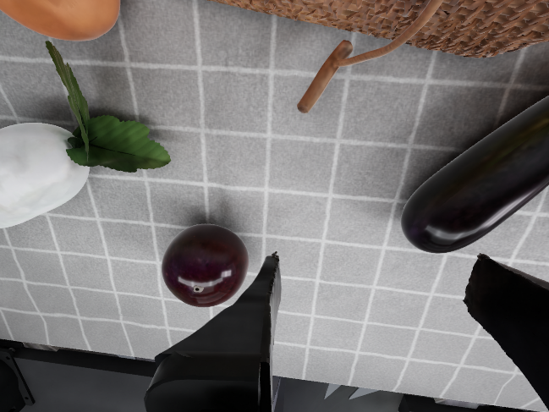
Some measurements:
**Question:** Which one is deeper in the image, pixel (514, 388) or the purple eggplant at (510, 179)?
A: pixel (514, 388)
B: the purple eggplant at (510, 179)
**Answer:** A

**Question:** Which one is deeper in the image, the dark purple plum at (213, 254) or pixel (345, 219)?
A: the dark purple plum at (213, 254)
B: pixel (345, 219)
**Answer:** B

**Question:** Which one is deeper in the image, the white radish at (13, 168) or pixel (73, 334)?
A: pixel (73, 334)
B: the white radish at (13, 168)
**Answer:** A

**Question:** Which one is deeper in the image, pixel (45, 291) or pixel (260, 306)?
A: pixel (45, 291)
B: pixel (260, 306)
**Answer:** A

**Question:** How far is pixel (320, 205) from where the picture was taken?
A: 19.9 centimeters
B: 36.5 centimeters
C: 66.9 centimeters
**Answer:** A

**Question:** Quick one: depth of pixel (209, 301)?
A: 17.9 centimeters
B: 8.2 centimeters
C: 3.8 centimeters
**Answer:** A

